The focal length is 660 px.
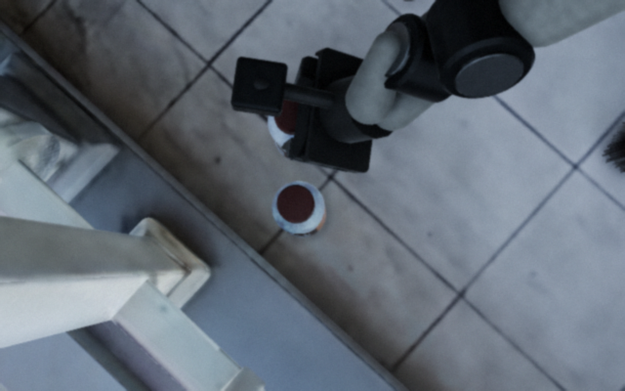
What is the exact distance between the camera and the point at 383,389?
0.60m

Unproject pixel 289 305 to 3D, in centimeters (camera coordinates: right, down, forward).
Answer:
(-2.1, 10.2, 60.8)

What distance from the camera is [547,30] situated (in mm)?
412

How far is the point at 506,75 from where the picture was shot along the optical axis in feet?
1.44

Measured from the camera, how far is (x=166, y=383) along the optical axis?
604 millimetres

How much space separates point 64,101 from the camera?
62.4 centimetres

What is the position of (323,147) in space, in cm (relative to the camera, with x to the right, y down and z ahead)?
(1.0, -4.2, 57.5)

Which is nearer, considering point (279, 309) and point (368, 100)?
point (368, 100)

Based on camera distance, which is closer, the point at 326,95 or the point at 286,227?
the point at 326,95

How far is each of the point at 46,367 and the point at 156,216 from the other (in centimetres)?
16.2

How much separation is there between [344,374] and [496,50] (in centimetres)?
32.5

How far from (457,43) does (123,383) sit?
39.1 centimetres

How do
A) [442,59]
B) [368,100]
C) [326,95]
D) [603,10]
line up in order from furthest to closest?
[326,95], [368,100], [442,59], [603,10]

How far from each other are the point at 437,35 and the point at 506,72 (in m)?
0.05

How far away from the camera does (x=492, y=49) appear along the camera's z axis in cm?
42.0

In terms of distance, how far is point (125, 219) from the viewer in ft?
2.04

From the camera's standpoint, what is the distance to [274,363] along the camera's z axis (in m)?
0.60
